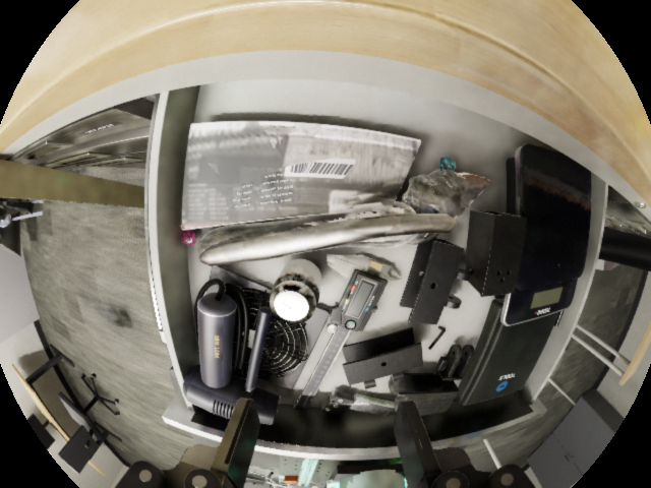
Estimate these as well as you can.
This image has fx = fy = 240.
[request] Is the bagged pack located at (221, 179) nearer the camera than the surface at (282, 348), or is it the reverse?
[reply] bagged pack located at (221, 179)
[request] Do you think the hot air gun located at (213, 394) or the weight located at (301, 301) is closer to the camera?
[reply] weight
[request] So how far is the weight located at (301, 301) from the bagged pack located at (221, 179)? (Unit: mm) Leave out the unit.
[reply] 118
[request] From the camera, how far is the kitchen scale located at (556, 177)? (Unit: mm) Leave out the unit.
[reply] 161
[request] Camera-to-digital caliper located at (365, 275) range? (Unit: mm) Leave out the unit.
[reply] 214
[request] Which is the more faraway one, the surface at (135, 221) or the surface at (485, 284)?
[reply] surface at (135, 221)
